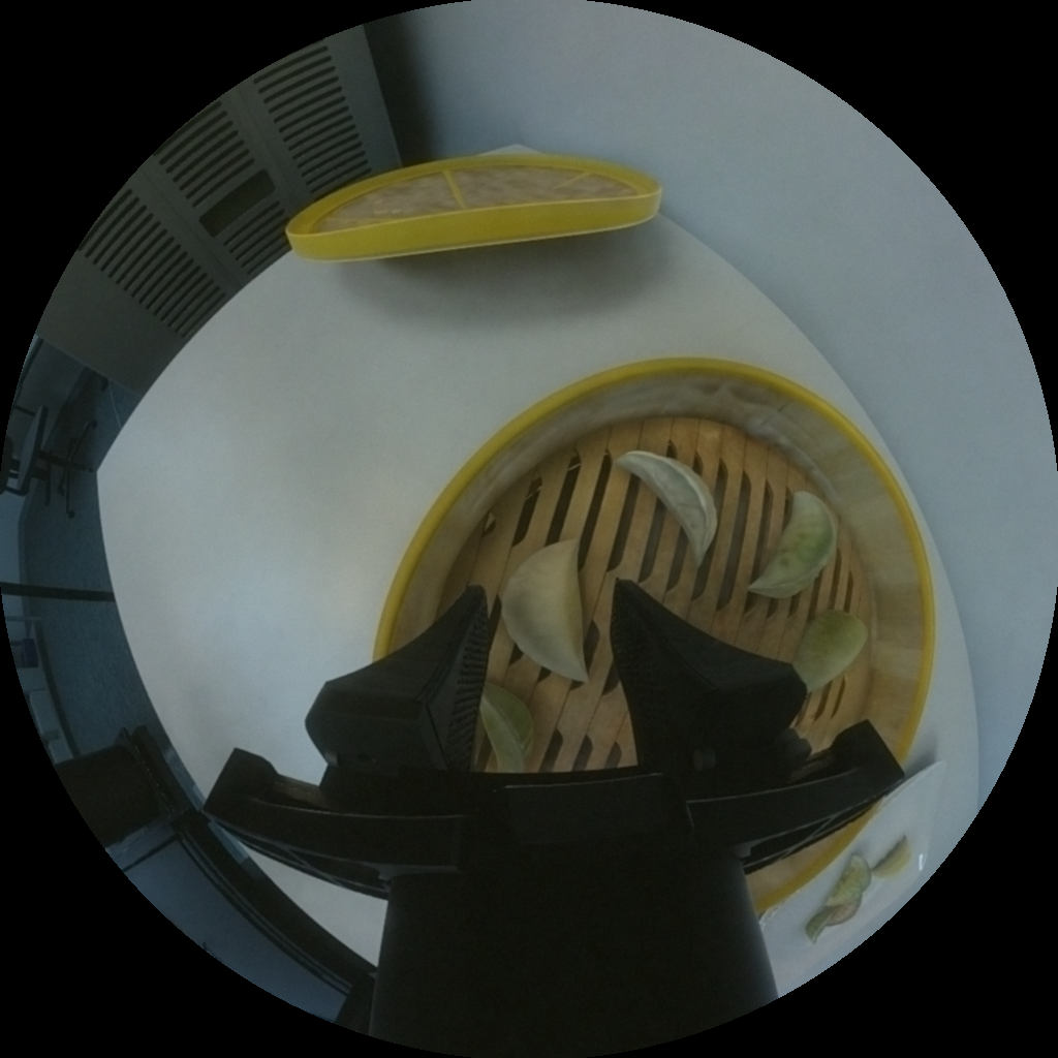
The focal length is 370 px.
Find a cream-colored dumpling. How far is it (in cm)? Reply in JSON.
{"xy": [551, 572], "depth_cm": 13.1}
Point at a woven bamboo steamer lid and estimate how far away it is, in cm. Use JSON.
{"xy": [551, 209], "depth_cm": 11.6}
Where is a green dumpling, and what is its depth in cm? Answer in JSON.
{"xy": [818, 653], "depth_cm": 13.0}
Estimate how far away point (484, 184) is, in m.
0.219
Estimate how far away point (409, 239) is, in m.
0.119
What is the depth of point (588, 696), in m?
0.143
